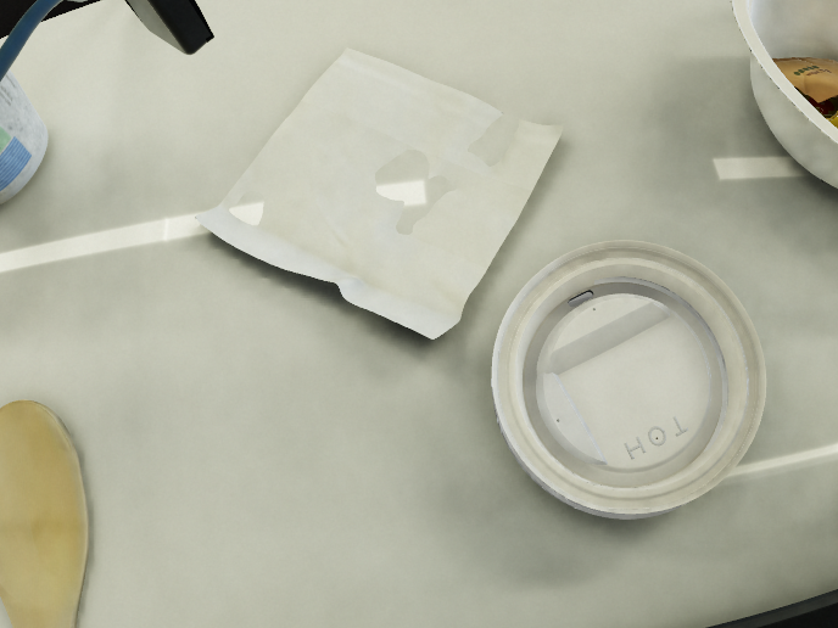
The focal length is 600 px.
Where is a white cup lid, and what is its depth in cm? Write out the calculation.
Location: (548, 387)
Endpoints: (537, 376), (589, 463)
Size in pixels = √((589 - 537)² + (463 - 376)²) = 101 px
Actual size ≈ 3.5 cm
Depth = focal length · actual size / size in pixels = 600 · 3.5 / 101 = 20.8 cm
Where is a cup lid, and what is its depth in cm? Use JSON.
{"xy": [613, 338], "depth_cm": 20.0}
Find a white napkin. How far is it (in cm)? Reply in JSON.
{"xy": [353, 106], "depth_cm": 26.4}
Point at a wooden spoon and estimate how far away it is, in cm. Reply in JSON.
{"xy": [44, 566], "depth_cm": 20.6}
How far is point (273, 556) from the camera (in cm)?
20.4
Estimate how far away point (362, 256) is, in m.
0.239
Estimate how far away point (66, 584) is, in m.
0.202
